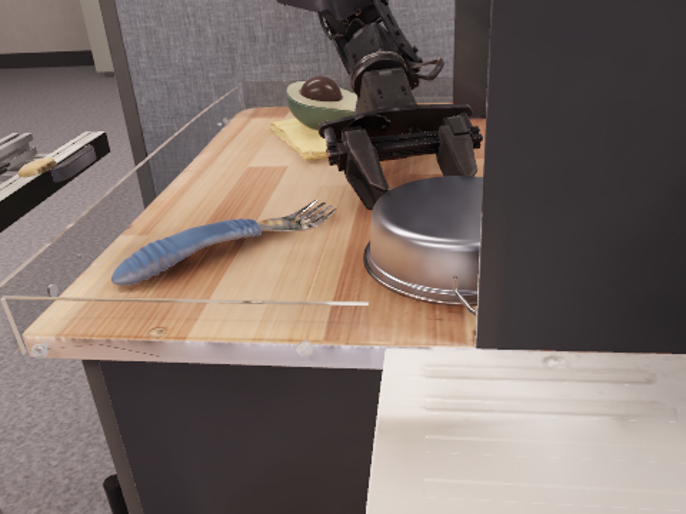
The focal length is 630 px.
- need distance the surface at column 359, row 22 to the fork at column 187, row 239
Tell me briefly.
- approx 218 millimeters
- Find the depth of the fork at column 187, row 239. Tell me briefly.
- 333 millimeters or so.
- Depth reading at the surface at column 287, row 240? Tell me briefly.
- 362 millimeters or so.
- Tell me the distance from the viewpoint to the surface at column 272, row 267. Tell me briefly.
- The camera is 334 millimeters from the surface at column 272, row 267.
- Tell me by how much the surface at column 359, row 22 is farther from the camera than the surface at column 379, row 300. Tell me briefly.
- Looks like 153 millimeters.
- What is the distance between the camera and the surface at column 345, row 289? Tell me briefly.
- Approximately 310 millimeters.
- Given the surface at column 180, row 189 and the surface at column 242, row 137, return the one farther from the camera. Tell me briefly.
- The surface at column 242, row 137 is deeper.
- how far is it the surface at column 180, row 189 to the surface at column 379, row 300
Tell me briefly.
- 207 millimeters or so.
